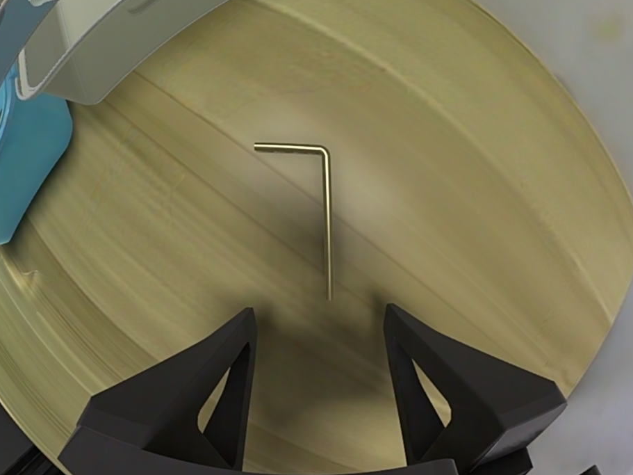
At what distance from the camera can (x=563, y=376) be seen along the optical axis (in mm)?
160

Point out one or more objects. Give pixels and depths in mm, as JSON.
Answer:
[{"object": "hex key", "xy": [326, 208], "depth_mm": 137}]

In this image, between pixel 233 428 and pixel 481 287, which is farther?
pixel 481 287

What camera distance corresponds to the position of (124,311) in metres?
0.146

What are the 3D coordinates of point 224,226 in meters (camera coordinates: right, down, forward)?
(-0.049, -0.006, 0.142)

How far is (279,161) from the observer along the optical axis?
13.9 cm

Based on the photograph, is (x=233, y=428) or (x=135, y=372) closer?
(x=233, y=428)

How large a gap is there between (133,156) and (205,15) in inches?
4.05

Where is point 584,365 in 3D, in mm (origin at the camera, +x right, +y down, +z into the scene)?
(262, 128, 160)

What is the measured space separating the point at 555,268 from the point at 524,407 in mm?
178

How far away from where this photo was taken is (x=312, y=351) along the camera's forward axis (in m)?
0.149

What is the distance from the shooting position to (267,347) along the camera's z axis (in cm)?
14.9

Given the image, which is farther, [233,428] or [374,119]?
[374,119]

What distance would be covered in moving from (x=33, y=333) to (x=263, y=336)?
9.07 inches

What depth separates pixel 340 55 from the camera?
0.134m

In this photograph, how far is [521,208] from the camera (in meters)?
0.144

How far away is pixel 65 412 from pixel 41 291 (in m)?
0.134

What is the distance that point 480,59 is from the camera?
5.29 inches
